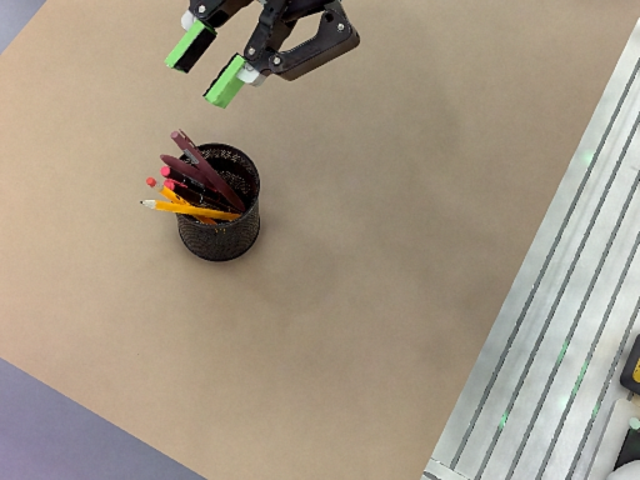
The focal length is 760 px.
- dist pixel x=139, y=288 to the dusky pink pen near x=233, y=199?
- 127 millimeters
- In three-dimensional space, how far apart are pixel x=86, y=29 and the yellow pencil near x=155, y=183?
- 314 millimeters
- depth from camera for the dusky pink pen near x=233, y=199
- 753 millimeters
- Assess if the yellow pencil near x=155, y=183 is at a larger distance from the camera than pixel x=86, y=29. (Y/N)
- N
- What distance is there between the black pen near x=199, y=186 and pixel x=274, y=340?
- 166 millimeters
- Tell me the distance between pixel x=404, y=449 and pixel x=251, y=303.
- 203 millimeters
